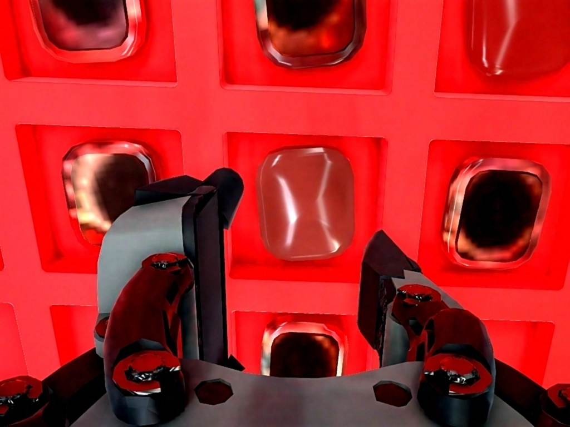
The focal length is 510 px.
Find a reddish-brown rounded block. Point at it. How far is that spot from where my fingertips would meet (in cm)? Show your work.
Where the fingertips would meet: pixel (298, 257), depth ≈ 15.8 cm
Reddish-brown rounded block: pixel (318, 222), depth ≈ 17.2 cm
Forward = object depth - fingertip depth = 17.2 - 15.8 = 1.4 cm
Right of the fingertips ≈ 0.7 cm
Down from the fingertips ≈ -1.0 cm
Total distance = √(forward² + right² + down²) = √(1.4² + 0.7² + (-1.0)²) = 1.9 cm
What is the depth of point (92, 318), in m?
0.197
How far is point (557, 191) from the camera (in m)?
0.178
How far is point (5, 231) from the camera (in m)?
0.171
